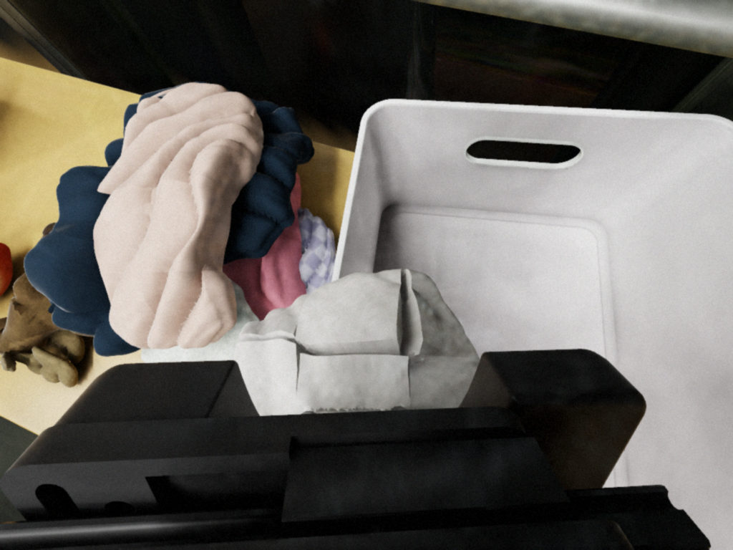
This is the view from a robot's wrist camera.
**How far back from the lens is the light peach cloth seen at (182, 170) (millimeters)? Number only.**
270

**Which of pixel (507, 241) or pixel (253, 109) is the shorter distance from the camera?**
pixel (253, 109)

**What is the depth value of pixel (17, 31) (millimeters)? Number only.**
563

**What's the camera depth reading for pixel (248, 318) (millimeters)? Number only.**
308

